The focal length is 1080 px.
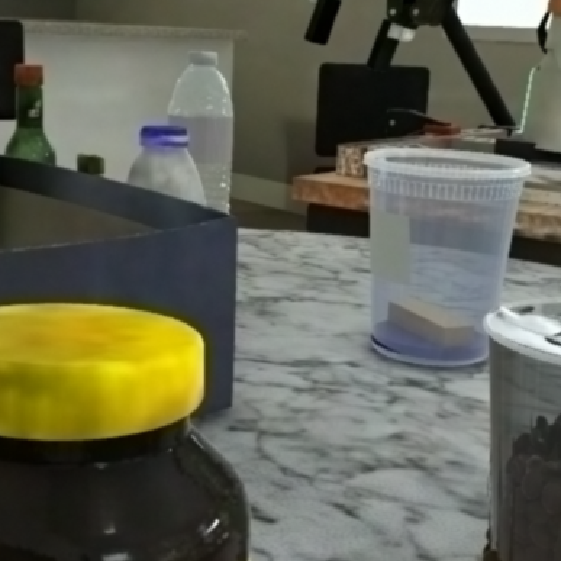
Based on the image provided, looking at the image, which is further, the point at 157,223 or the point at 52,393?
the point at 157,223

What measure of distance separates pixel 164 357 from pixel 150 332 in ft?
0.064

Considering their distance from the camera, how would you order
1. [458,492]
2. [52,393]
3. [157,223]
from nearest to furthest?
1. [52,393]
2. [458,492]
3. [157,223]

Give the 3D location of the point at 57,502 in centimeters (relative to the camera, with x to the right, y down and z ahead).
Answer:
(-4.4, 4.4, 21.0)

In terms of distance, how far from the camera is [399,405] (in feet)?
2.187

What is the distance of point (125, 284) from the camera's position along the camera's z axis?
1.813ft

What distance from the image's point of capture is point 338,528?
1.636ft

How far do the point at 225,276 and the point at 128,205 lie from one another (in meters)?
0.112

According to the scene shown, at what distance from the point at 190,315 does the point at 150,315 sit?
34.6cm

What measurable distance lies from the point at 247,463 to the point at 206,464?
1.108ft

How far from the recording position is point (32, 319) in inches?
9.48

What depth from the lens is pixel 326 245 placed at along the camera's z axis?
1.137 m

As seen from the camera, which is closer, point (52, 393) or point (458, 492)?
point (52, 393)

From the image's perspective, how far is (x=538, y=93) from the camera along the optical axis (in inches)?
47.11

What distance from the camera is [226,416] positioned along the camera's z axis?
2.076 feet

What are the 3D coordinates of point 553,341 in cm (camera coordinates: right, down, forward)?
(9.6, 2.2, 38.0)

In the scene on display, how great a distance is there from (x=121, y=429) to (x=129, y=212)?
0.488 m

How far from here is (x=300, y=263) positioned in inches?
41.30

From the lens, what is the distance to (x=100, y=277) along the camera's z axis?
0.539m

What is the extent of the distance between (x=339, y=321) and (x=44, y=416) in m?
0.649

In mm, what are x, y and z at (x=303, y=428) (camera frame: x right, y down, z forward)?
(13, 86, 620)

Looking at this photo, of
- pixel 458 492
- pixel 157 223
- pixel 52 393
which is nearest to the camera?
pixel 52 393
